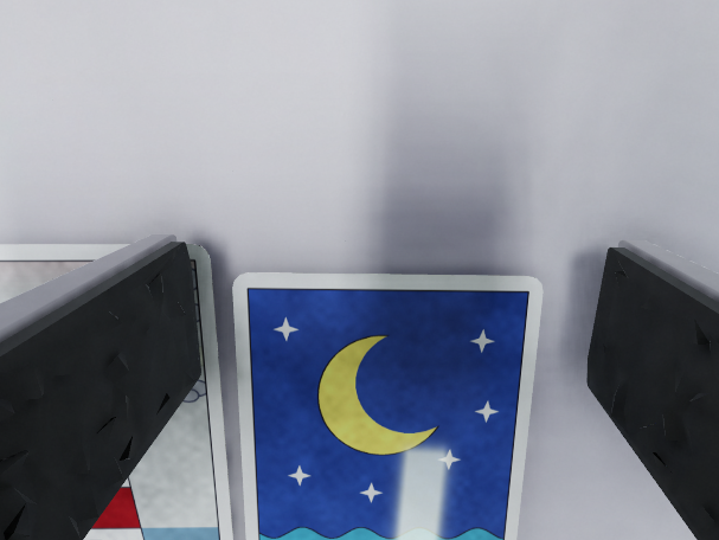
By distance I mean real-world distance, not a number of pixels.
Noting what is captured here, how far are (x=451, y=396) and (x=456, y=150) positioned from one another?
0.156 feet

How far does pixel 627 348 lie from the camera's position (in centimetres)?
6.6

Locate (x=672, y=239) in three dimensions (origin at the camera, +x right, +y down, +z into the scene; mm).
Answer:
(59, -6, 91)

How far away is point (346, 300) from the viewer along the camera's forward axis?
0.09 m

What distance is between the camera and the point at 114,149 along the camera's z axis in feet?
0.29

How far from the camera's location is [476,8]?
3.20 inches

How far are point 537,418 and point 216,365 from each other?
66 millimetres

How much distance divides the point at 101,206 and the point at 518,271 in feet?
0.26

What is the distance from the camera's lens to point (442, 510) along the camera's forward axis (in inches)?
4.06

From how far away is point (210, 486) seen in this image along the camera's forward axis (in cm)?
10.2

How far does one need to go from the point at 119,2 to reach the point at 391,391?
0.08m

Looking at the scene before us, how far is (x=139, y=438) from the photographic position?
0.06 meters

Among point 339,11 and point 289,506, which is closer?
point 339,11

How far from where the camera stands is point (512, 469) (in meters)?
0.10

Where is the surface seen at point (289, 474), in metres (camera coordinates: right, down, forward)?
(-0.014, 0.042, 0.101)

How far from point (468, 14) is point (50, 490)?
0.285 feet

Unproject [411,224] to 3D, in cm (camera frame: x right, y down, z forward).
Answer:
(1.0, -0.8, 9.0)

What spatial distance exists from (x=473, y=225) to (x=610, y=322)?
0.097 feet

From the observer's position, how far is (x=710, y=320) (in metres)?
0.05
